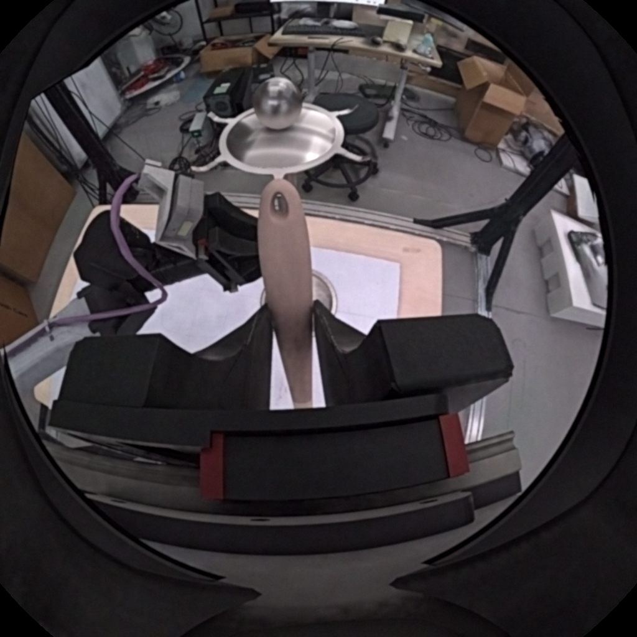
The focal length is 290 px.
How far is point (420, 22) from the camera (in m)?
0.805
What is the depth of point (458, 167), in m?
1.483
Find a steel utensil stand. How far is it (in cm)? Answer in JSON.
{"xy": [290, 141], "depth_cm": 16.1}
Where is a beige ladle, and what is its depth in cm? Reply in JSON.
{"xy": [281, 265], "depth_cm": 12.2}
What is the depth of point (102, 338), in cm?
3.6
